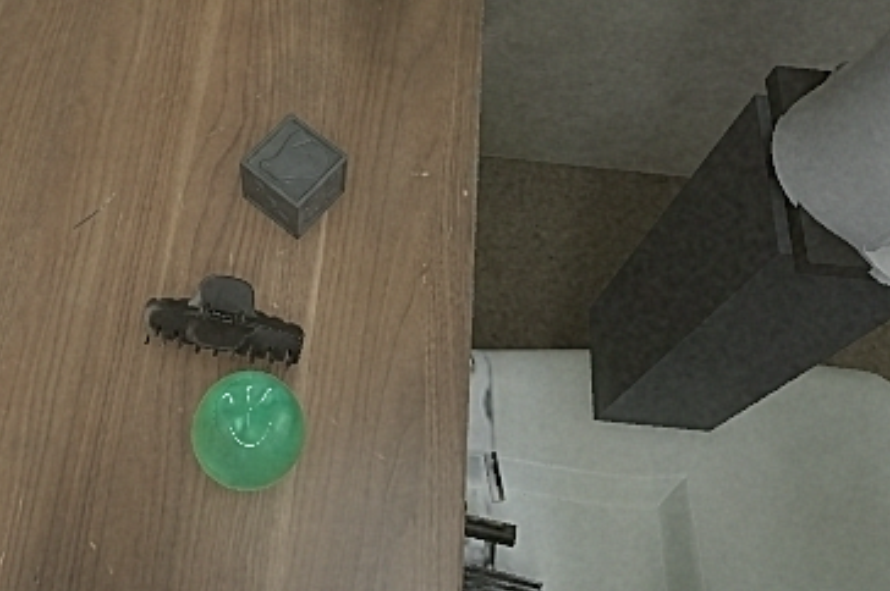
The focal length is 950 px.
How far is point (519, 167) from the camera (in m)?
1.705
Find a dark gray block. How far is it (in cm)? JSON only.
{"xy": [304, 186], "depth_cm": 64.2}
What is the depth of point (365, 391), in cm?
62.7
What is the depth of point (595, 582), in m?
1.070
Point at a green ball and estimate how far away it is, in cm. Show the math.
Pixel: (240, 421)
Opposite edges: (248, 371), (248, 490)
Apparent span = 490 - 371 = 119 px
Physical span ~ 6.9 cm
Depth = focal length * physical span / apparent span = 950 * 6.9 / 119 = 55.1 cm
